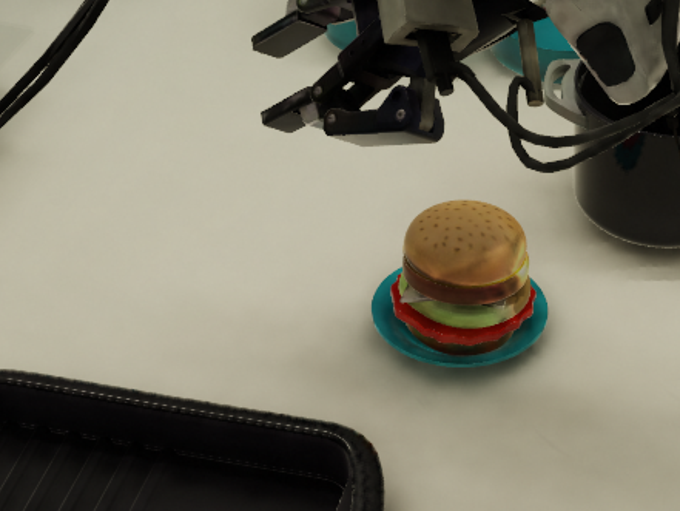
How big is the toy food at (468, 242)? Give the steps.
Real span ≈ 6.6 cm
Endpoints: (404, 242), (527, 242)
Span in pixels = 527 − 404 = 123 px
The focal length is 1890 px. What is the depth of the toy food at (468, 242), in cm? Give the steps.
Distance = focal length × real span ÷ span in pixels = 1890 × 6.6 ÷ 123 = 101.4 cm
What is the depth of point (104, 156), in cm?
117.6
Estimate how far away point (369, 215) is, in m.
1.132
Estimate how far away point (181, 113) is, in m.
1.210
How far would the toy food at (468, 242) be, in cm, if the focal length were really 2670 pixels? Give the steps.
Distance = focal length × real span ÷ span in pixels = 2670 × 6.6 ÷ 123 = 143.3 cm
